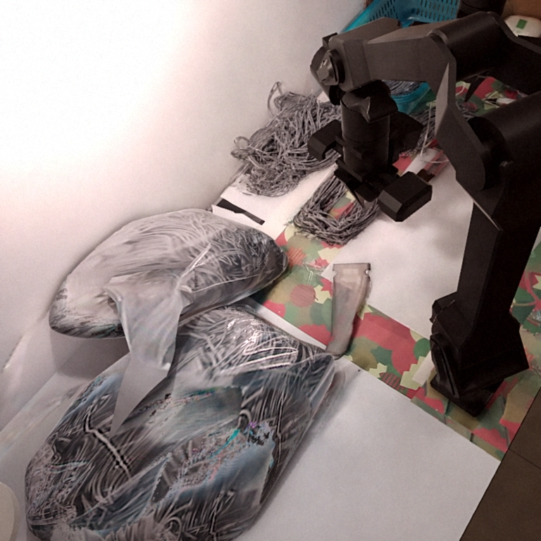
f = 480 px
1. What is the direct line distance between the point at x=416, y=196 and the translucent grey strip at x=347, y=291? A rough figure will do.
17 cm
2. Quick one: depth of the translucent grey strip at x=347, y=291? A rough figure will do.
69 cm
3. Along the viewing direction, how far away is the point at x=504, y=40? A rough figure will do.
32 cm
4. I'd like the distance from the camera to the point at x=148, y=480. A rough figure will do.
55 cm
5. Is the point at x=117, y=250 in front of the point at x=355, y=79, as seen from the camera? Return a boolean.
False
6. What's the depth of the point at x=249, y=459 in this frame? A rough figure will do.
56 cm
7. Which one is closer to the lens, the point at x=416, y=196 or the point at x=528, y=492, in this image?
The point at x=416, y=196
